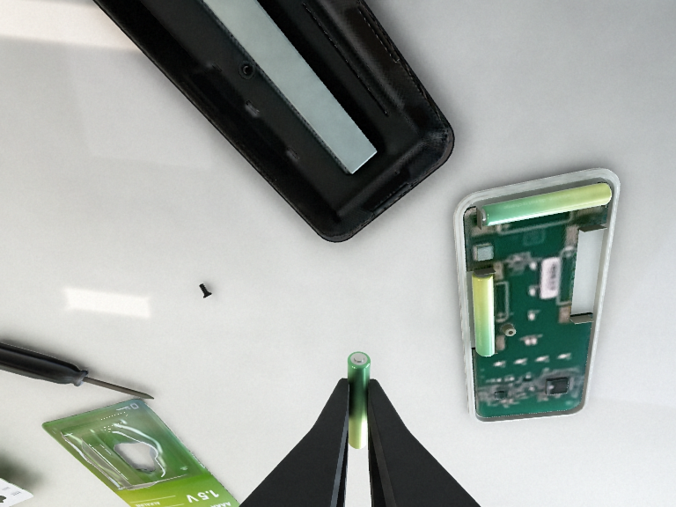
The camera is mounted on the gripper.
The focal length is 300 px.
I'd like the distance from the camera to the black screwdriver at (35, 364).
~158 mm
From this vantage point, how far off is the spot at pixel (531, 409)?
~156 mm
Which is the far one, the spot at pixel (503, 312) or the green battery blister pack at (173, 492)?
the green battery blister pack at (173, 492)
